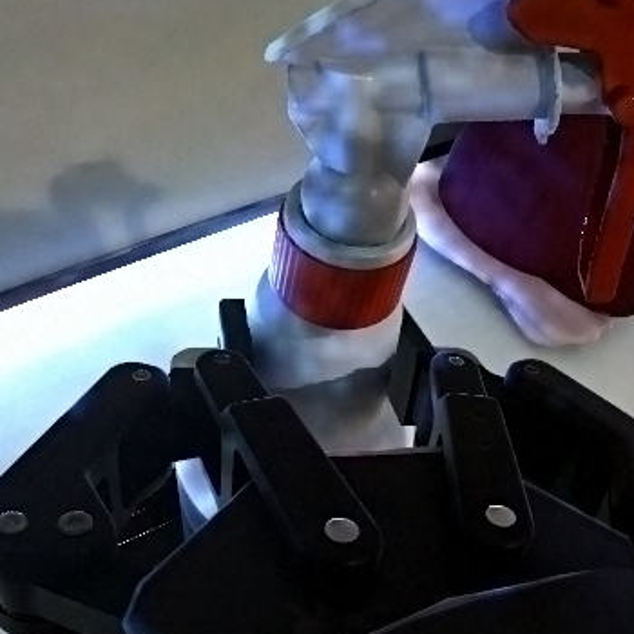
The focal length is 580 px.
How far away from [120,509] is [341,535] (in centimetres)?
5.3

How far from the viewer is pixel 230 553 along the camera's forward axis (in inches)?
3.06

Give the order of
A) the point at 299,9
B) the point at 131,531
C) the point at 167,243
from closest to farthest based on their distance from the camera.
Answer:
1. the point at 131,531
2. the point at 299,9
3. the point at 167,243

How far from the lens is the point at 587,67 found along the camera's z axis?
8.9 cm

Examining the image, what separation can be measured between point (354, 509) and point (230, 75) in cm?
37.2

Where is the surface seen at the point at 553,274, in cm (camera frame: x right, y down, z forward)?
(23.2, -3.8, 53.1)

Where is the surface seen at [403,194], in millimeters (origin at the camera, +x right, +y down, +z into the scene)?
(17, -24, 113)

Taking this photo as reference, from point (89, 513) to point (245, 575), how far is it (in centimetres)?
2.5

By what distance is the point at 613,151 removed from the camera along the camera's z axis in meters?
0.11

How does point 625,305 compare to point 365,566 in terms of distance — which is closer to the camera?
point 365,566

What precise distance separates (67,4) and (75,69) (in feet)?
0.15

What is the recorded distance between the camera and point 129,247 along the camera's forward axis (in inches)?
17.56

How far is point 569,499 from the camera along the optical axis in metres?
0.12

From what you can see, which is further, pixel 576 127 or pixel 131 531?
pixel 576 127

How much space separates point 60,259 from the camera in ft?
1.35

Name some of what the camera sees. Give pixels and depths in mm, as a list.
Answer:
- pale pinkish cloth (524,290): 525 mm

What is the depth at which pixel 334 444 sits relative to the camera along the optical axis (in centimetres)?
15.9

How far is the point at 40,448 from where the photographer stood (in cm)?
8.9
